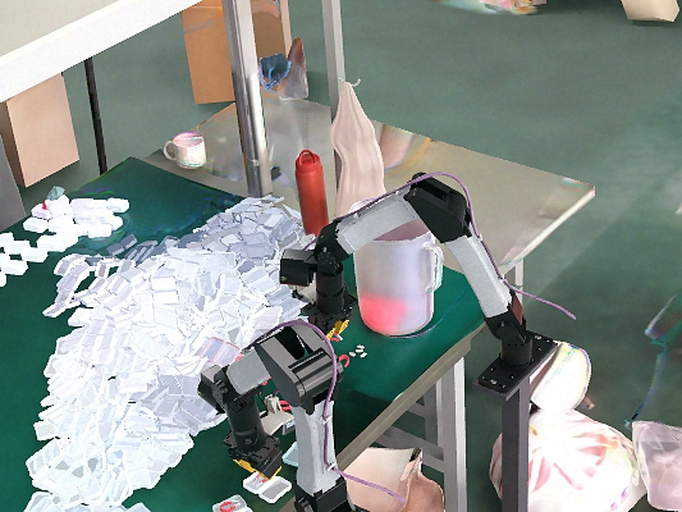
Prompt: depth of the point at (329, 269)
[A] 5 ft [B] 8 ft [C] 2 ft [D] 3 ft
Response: B

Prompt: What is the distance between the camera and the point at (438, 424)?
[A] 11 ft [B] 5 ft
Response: A

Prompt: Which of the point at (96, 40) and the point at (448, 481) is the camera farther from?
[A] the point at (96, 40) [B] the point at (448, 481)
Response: B

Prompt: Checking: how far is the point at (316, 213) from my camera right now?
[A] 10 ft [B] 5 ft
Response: A

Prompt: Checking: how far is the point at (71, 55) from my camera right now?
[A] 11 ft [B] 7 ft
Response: B

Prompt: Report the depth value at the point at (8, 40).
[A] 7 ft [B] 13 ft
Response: A

